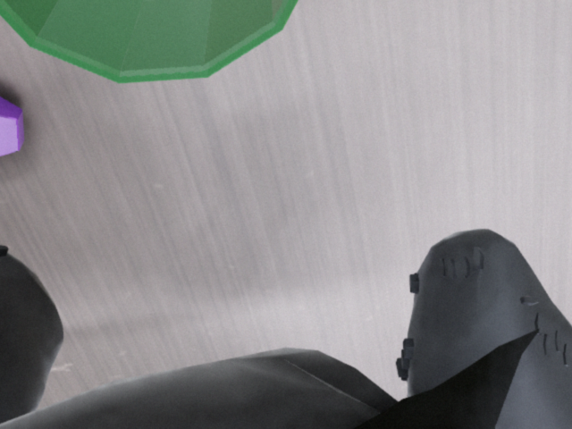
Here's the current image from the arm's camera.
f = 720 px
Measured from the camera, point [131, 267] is 20.9 cm away.
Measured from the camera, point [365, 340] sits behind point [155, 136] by 4.9 cm.
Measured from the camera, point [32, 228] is 19.9 cm away.
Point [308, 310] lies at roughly 22.3 cm from the camera.
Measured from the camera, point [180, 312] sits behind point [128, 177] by 3.1 cm.
